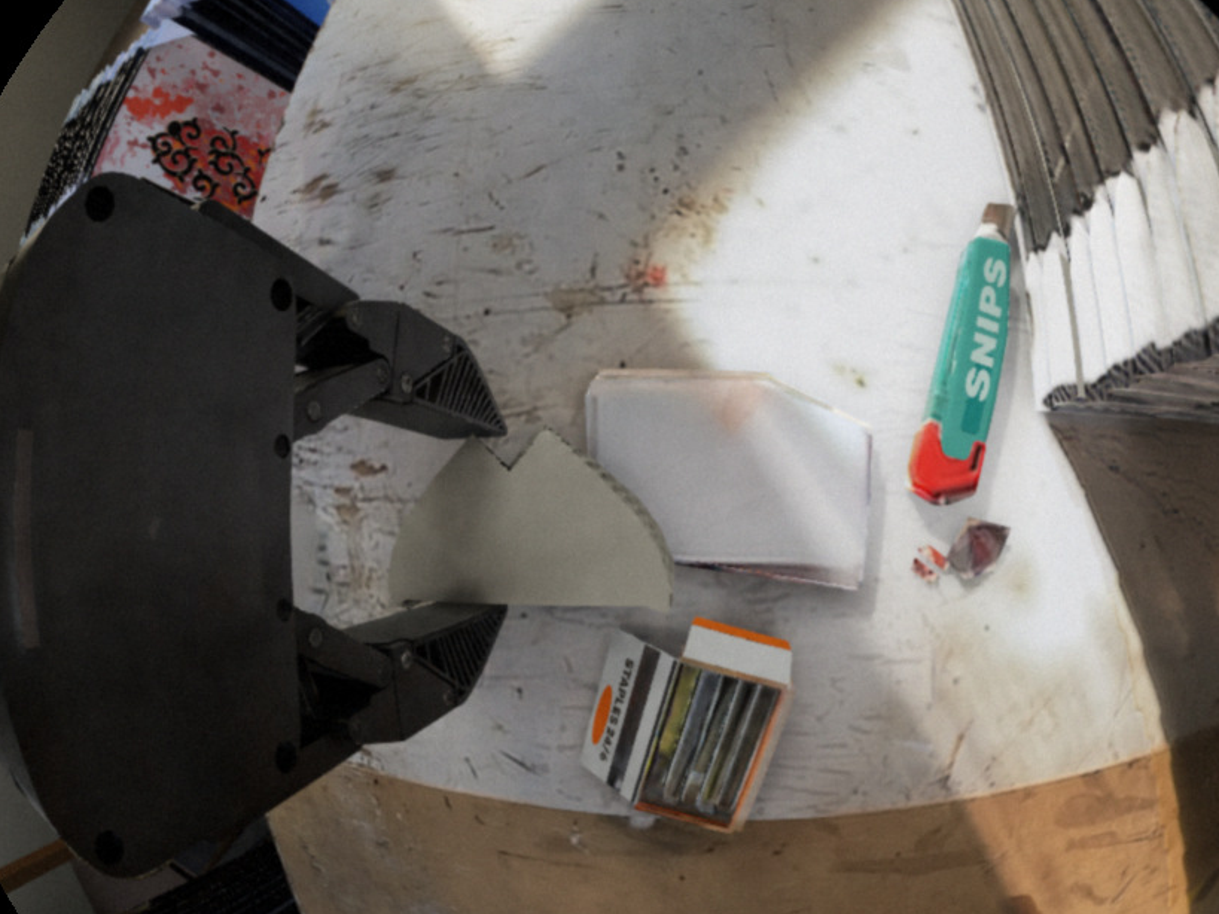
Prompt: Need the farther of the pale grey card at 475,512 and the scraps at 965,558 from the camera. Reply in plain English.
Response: Comparing the scraps at 965,558 and the pale grey card at 475,512, the more distant object is the scraps.

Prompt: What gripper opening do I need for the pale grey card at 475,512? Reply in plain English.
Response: Edge to edge, the pale grey card at 475,512 spans 5.3 cm.

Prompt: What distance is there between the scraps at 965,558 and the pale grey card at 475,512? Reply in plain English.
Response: The scraps at 965,558 and the pale grey card at 475,512 are 18.9 cm apart.

